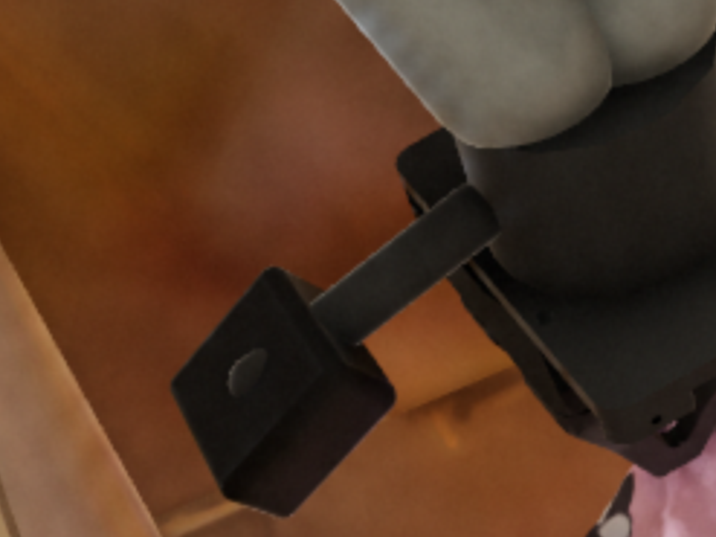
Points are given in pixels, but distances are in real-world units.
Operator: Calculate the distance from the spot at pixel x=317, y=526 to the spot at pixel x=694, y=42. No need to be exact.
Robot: 0.33 m.
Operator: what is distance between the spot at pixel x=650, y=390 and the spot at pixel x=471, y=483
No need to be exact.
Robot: 0.28 m.
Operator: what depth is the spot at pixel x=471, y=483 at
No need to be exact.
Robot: 0.55 m.
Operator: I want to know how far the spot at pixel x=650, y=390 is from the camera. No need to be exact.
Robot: 0.28 m.
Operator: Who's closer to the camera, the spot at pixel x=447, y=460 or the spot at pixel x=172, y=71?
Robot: The spot at pixel x=172, y=71.
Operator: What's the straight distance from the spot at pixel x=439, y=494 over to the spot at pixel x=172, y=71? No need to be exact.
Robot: 0.23 m.
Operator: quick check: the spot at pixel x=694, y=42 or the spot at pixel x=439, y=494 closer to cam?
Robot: The spot at pixel x=694, y=42.
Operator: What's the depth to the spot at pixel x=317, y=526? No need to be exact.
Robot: 0.55 m.
